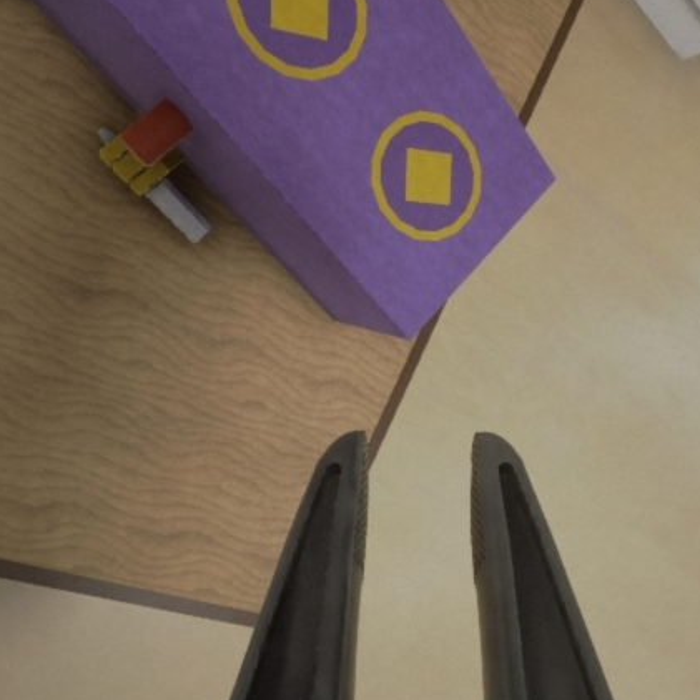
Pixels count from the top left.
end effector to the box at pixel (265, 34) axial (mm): 167
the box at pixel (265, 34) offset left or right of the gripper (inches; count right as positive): -2.2
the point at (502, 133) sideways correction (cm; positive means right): 3.9
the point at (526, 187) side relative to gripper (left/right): right
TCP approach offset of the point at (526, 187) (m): 0.185
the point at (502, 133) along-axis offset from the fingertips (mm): 193
